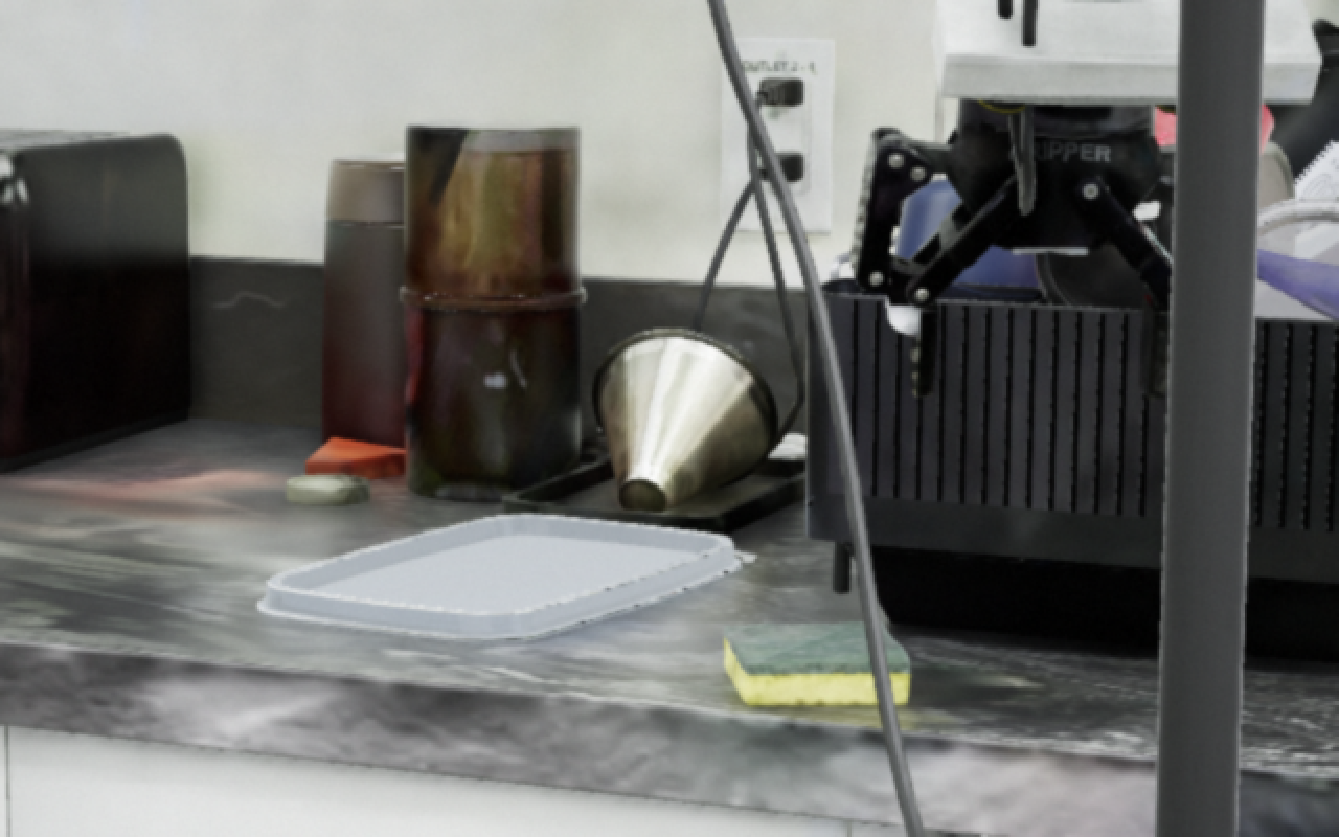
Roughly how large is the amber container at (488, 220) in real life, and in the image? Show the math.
Physical size ≈ 10.7 cm
Edges: (492, 119), (492, 311)
Size in pixels = 311 − 119 = 192 px
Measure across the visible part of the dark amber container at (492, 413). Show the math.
Physical size ≈ 10.6 cm
Edges: (492, 312), (492, 501)
Size in pixels = 501 − 312 = 189 px
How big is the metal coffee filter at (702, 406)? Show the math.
Physical size ≈ 9.4 cm
Edges: (604, 435), (769, 388)
Size in pixels = √((769 − 604)² + (435 − 388)²) = 172 px
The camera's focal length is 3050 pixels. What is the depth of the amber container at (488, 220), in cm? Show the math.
Depth = focal length × physical size ÷ size in pixels = 3050 × 10.7 ÷ 192 = 170.0 cm
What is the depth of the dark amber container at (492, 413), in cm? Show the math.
Depth = focal length × physical size ÷ size in pixels = 3050 × 10.6 ÷ 189 = 171.1 cm
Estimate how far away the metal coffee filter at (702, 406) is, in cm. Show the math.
Depth = focal length × physical size ÷ size in pixels = 3050 × 9.4 ÷ 172 = 166.7 cm
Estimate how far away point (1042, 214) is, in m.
1.181
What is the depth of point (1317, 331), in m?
1.277
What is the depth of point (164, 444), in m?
1.887
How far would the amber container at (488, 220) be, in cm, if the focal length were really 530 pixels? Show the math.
Depth = focal length × physical size ÷ size in pixels = 530 × 10.7 ÷ 192 = 29.5 cm
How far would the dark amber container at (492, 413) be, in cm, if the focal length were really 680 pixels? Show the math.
Depth = focal length × physical size ÷ size in pixels = 680 × 10.6 ÷ 189 = 38.1 cm
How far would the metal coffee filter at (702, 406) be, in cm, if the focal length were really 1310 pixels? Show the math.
Depth = focal length × physical size ÷ size in pixels = 1310 × 9.4 ÷ 172 = 71.6 cm
